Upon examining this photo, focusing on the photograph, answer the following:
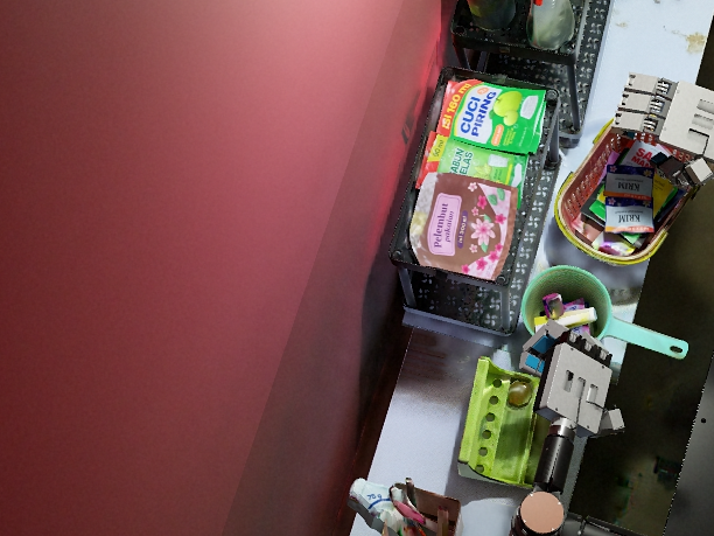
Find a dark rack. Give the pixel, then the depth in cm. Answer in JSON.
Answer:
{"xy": [405, 259], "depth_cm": 261.1}

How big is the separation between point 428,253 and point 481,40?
1.176 ft

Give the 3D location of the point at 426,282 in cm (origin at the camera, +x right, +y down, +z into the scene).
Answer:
(12.4, 2.5, 290.0)

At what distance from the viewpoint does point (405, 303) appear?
2868mm

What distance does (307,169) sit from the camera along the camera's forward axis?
2114 millimetres

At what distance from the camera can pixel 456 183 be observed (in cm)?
260.6

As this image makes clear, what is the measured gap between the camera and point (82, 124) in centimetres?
136.6

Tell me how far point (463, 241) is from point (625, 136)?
321 mm

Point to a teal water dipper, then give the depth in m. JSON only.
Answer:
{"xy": [575, 277], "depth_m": 2.763}

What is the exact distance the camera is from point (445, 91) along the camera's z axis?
2.686 metres

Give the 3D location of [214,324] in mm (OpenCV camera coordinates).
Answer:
(-167, 66, 1893)

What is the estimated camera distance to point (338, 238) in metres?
2.393

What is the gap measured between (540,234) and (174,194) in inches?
52.42

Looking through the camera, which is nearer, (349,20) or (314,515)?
(349,20)

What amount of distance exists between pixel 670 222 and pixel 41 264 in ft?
5.223

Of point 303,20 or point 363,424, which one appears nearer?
point 303,20

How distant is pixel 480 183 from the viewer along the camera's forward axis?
2.596m

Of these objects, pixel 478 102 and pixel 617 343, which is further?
pixel 617 343

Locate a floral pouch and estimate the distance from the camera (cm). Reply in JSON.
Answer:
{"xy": [448, 228], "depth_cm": 260.0}

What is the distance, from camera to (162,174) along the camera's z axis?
1589 mm
